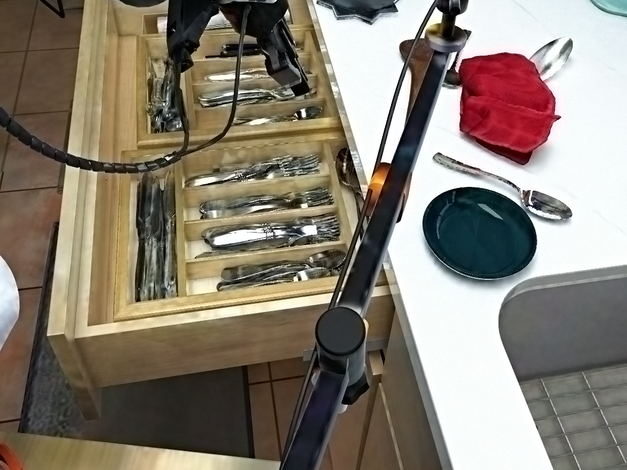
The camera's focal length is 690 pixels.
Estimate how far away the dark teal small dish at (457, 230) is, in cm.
74.8
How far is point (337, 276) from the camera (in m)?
0.921
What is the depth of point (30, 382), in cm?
158.2
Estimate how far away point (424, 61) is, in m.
1.033
